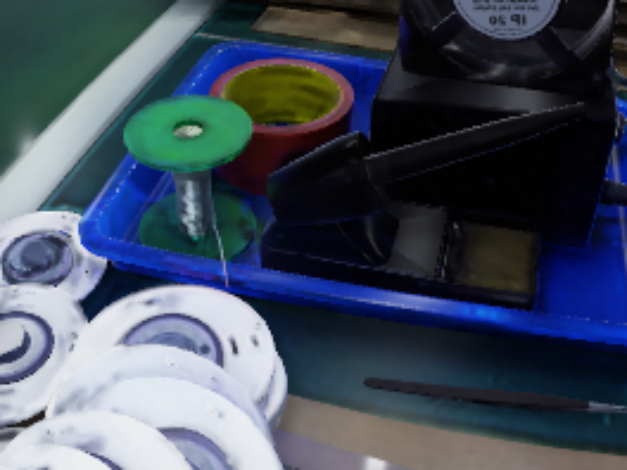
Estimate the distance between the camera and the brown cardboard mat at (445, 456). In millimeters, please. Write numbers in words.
Three hundred forty-six millimetres.
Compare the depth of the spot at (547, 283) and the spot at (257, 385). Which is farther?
The spot at (547, 283).
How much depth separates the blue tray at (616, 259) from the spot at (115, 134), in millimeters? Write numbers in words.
Ninety-eight millimetres.
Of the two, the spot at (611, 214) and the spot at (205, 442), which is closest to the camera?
The spot at (205, 442).
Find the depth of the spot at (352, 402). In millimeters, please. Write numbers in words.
Three hundred seventy-five millimetres.
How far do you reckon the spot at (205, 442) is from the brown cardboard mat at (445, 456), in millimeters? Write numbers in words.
One hundred nine millimetres.
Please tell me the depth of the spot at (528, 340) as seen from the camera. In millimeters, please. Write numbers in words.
Four hundred one millimetres.
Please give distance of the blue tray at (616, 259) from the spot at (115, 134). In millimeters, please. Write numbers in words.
Three hundred forty-five millimetres.
